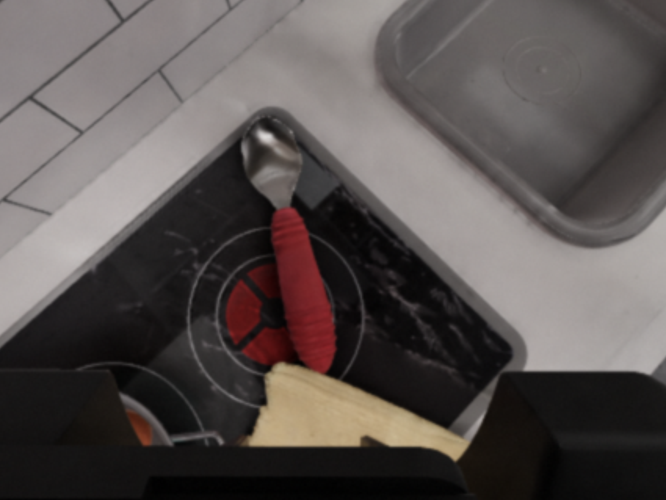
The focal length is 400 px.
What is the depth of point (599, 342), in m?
0.200
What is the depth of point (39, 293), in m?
0.218
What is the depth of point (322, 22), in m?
0.248
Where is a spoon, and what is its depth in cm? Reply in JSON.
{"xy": [282, 160], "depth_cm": 22.3}
